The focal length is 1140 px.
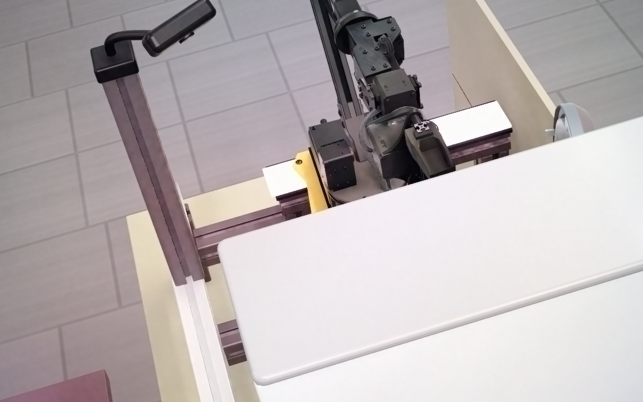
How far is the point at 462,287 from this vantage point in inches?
31.61

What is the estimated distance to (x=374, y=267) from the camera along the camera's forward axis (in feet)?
2.720

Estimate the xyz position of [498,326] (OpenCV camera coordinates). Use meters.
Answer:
(0.125, 0.089, 0.804)

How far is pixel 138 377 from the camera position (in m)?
2.524

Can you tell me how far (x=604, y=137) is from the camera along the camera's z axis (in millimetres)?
890

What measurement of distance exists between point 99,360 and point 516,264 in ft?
6.248

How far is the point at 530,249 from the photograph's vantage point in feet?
2.685

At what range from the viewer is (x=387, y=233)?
2.794 ft

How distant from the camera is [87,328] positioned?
2.652 meters

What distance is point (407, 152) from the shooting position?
38.70 inches

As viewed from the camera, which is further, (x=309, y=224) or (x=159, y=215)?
(x=159, y=215)

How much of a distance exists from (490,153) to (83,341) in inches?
55.24

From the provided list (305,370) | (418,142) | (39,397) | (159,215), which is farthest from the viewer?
(39,397)

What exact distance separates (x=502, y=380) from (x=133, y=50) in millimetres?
586

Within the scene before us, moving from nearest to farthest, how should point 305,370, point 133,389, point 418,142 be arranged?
1. point 305,370
2. point 418,142
3. point 133,389

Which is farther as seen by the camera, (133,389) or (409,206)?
(133,389)

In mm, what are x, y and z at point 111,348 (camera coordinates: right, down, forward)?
(-478, 337, 2595)

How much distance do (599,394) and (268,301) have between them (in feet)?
0.909

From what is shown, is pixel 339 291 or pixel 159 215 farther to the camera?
pixel 159 215

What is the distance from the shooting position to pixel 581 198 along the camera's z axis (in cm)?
84.7

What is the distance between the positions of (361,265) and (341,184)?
1.608ft

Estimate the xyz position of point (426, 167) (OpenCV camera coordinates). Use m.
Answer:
(0.085, -0.028, 0.925)

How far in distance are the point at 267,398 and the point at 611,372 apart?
274 mm
